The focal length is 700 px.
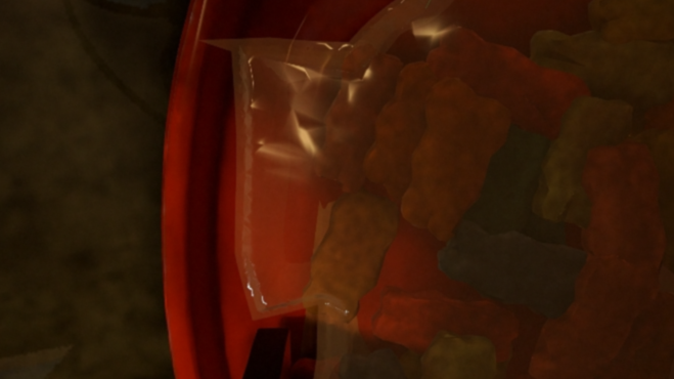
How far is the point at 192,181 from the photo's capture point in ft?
0.465

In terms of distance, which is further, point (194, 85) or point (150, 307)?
point (150, 307)

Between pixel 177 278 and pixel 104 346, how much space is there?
0.114ft

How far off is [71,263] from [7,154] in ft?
0.092

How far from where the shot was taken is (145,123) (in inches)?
5.99

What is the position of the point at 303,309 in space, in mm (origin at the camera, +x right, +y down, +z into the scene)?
(-8, 26, 156)

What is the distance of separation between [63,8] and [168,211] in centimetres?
4.8

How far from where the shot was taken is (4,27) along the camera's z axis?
0.482ft

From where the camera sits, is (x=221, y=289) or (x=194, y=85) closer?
(x=194, y=85)

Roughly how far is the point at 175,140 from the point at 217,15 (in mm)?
25

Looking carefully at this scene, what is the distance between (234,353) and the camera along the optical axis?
0.161m

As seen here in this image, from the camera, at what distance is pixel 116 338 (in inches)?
6.45

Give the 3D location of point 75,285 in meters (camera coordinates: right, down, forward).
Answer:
(-0.060, 0.022, 0.161)

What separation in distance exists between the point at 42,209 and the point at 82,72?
0.032 m

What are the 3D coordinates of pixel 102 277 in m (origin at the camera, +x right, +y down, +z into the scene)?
(-0.054, 0.020, 0.160)

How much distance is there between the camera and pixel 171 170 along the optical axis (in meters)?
0.139

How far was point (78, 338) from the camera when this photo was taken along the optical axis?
0.537 feet

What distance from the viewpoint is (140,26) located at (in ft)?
0.483

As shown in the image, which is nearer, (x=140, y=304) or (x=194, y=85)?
(x=194, y=85)

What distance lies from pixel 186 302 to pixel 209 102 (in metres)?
0.041

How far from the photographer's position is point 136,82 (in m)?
0.150
